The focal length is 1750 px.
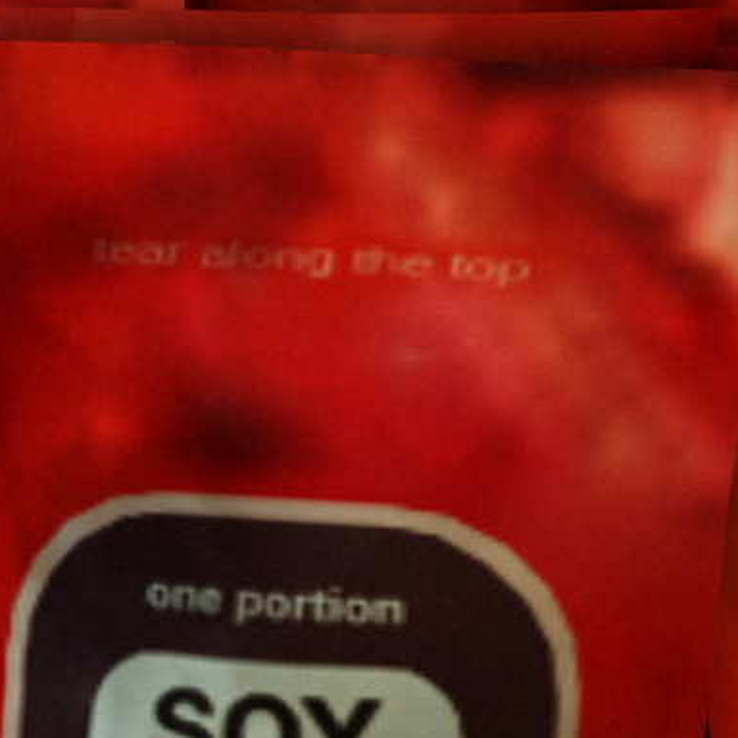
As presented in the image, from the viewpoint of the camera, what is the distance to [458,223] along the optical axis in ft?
0.30

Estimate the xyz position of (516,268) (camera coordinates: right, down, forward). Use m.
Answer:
(0.008, -0.005, 0.091)

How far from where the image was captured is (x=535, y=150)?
91 mm

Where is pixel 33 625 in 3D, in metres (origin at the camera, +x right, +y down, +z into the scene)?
(-0.018, 0.014, 0.095)

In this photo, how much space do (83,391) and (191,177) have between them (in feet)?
0.04

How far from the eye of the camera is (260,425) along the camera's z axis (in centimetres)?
9.0

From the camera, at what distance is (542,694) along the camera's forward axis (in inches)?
3.76

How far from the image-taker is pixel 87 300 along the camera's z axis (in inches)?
3.58

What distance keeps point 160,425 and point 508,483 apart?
1.8cm

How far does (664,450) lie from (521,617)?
12 mm

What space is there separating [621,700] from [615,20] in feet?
0.13

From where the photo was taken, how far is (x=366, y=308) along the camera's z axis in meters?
0.09

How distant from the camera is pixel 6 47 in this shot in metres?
0.09

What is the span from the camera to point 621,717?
0.320ft
